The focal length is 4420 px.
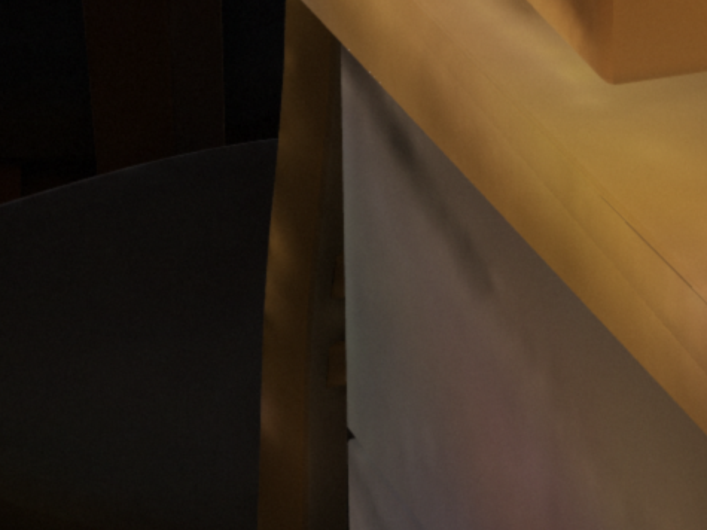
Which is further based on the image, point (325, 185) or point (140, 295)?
point (140, 295)

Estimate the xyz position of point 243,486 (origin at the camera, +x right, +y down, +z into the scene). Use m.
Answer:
(-0.049, 0.099, 1.985)

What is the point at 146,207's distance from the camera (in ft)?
7.44

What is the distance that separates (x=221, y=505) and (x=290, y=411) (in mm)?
163

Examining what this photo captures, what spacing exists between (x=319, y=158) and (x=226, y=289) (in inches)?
17.13

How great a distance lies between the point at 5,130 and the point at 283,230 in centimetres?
70.0

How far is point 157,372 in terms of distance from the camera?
208.2 cm

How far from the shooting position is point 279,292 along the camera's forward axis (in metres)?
1.79

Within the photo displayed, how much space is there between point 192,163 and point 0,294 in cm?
19.9

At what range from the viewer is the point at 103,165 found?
2.41 m

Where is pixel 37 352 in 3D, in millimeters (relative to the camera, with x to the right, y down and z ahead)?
(-150, 41, 2103)

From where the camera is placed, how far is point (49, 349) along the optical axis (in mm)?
2106

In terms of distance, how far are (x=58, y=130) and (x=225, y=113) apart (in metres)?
0.10

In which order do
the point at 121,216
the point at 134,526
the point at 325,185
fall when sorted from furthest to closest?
the point at 121,216 > the point at 134,526 > the point at 325,185

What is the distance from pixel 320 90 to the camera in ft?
5.65

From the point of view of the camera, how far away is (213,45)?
7.840 ft

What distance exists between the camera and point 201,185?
2296 millimetres

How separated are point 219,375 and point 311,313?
30.2 centimetres

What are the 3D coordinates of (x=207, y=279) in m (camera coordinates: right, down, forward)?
(-0.072, 0.007, 2.180)

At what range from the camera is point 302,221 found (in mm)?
1762

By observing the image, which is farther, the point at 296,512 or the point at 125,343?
the point at 125,343

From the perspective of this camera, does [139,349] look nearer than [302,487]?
No

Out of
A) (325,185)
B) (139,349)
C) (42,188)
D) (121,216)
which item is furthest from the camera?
(42,188)
